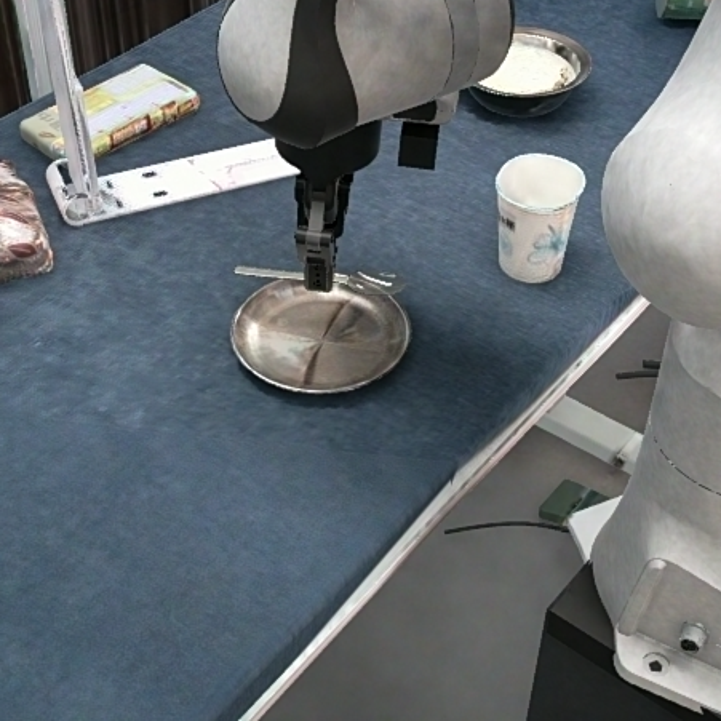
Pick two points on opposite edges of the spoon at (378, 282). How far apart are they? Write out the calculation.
Physical size ≈ 5.0 cm
Opposite edges: (340, 282), (405, 282)
Size in the image = 405 − 340 = 65 px
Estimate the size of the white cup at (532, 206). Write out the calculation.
Physical size ≈ 10.5 cm
Opposite edges: (512, 277), (548, 155)
Size in the image = √((548 − 512)² + (277 − 155)²) = 127 px
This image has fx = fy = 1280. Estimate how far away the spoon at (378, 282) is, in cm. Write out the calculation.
Depth = focal length × physical size / size in the image = 1280 × 5.0 / 65 = 98.5 cm
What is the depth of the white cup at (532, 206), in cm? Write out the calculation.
Depth = focal length × physical size / size in the image = 1280 × 10.5 / 127 = 105.8 cm
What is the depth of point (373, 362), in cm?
98.5
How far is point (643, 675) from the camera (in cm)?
75.8
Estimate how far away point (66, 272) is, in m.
1.05
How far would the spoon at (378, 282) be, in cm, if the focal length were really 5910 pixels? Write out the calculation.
Depth = focal length × physical size / size in the image = 5910 × 5.0 / 65 = 454.6 cm
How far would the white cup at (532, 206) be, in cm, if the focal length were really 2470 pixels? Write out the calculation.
Depth = focal length × physical size / size in the image = 2470 × 10.5 / 127 = 204.2 cm
